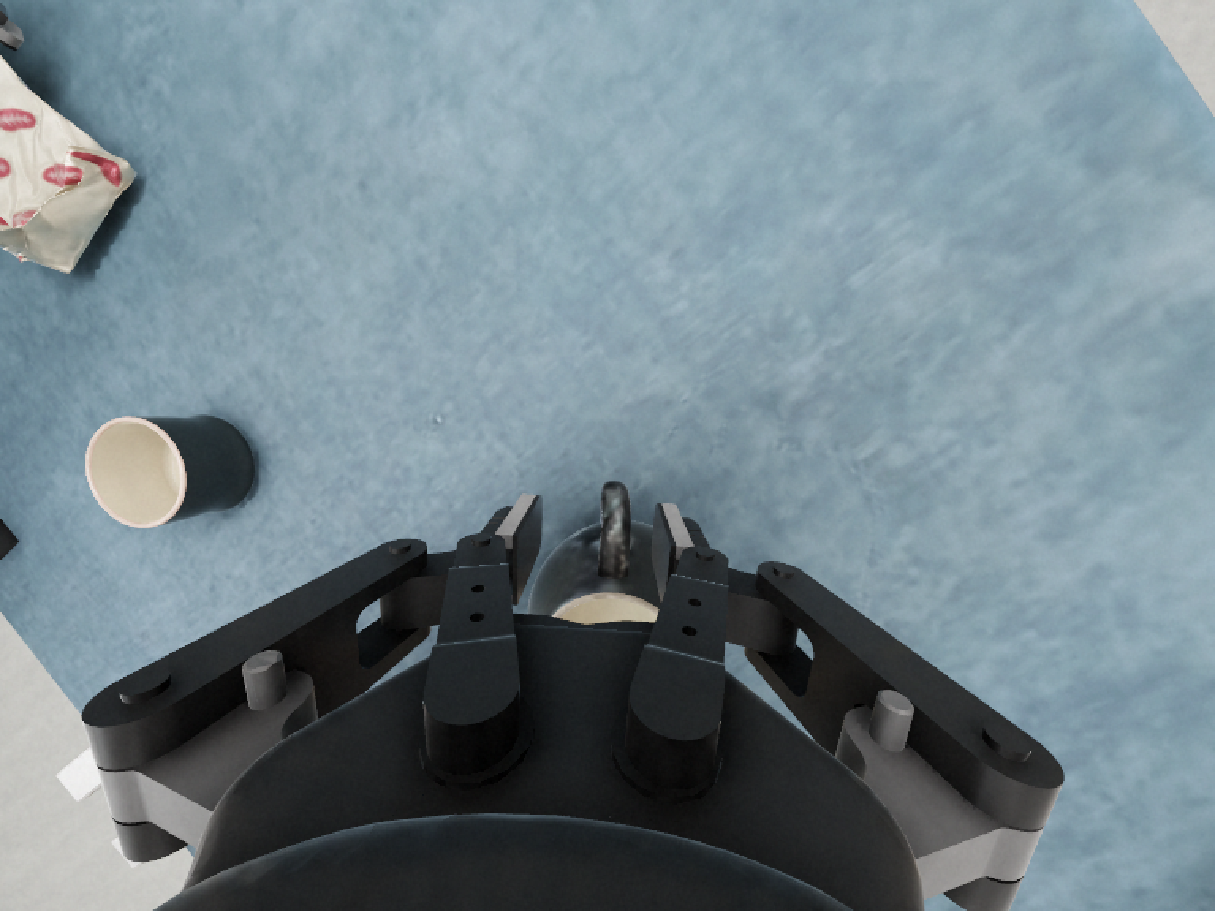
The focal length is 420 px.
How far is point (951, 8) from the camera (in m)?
0.187
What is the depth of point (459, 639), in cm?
6.7
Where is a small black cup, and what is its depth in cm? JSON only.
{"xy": [127, 457], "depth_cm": 23.0}
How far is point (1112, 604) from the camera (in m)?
0.207
